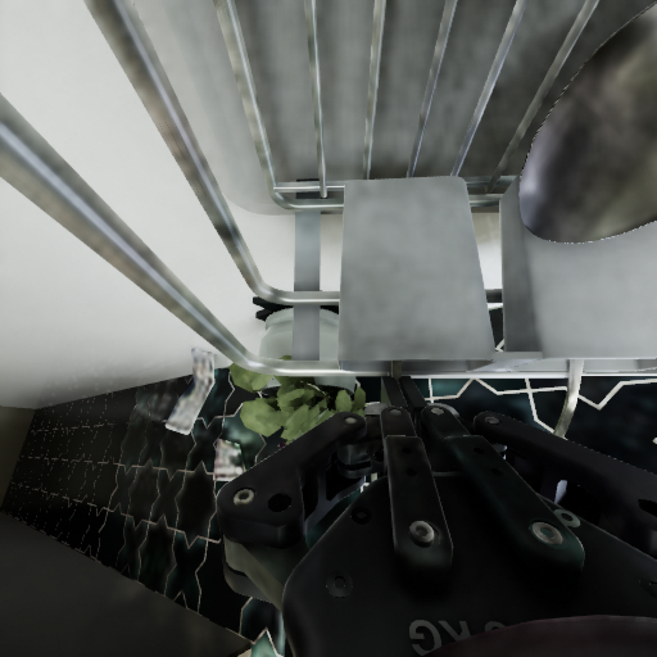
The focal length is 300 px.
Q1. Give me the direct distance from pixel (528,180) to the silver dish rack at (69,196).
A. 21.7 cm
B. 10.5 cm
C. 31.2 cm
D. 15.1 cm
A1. D. 15.1 cm

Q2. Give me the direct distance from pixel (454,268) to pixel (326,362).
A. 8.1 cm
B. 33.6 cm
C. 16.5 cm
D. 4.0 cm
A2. A. 8.1 cm

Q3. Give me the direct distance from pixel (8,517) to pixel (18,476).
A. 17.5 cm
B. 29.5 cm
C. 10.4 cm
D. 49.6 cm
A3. A. 17.5 cm

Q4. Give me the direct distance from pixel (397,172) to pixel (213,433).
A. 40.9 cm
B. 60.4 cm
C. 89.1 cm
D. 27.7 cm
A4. B. 60.4 cm

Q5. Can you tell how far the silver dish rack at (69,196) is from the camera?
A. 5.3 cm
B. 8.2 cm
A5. A. 5.3 cm

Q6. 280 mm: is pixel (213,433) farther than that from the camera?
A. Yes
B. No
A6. A. Yes

